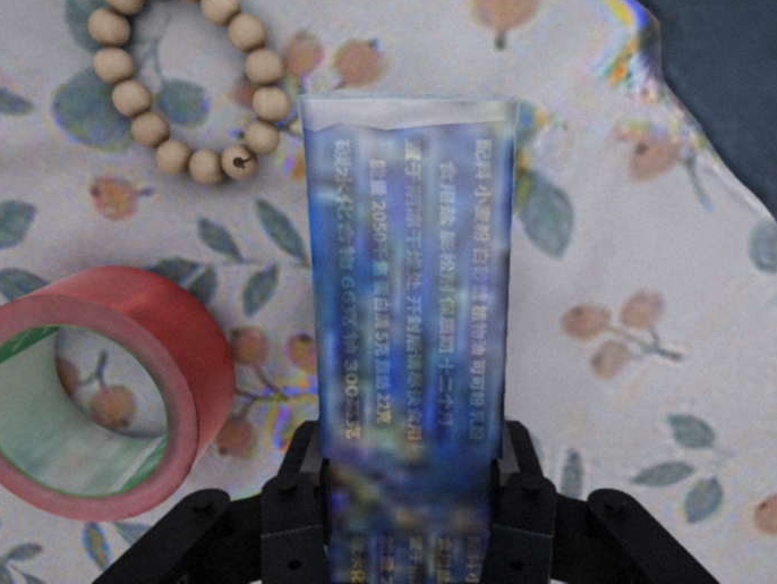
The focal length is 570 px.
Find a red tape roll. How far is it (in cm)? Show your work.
Location: (121, 483)
Edges: (111, 265), (111, 521)
Size in pixels = 521 - 265 = 256 px
Real size: about 10.8 cm
Distance = focal length * real size / size in pixels = 570 * 10.8 / 256 = 24.0 cm
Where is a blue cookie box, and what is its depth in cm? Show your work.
Location: (409, 433)
Edges: (315, 336), (507, 336)
Size in pixels = 507 - 315 = 192 px
Real size: about 4.7 cm
Distance = focal length * real size / size in pixels = 570 * 4.7 / 192 = 14.0 cm
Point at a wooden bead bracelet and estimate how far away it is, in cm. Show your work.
Location: (248, 34)
Edges: (120, 112), (264, 25)
Size in pixels = sqrt((264 - 120)^2 + (112 - 25)^2) = 168 px
Real size: about 6.9 cm
Distance = focal length * real size / size in pixels = 570 * 6.9 / 168 = 23.4 cm
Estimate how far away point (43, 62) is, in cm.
23.8
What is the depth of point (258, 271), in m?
0.258
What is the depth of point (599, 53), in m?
0.212
